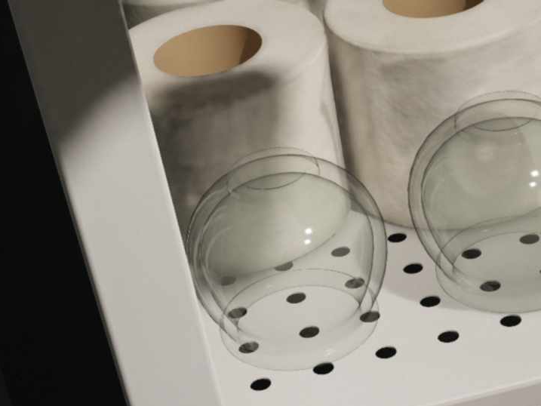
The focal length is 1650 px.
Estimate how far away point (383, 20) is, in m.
0.688
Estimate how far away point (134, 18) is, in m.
0.759
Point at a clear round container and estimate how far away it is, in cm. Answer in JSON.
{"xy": [274, 208], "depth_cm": 61.6}
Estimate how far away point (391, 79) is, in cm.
67.3
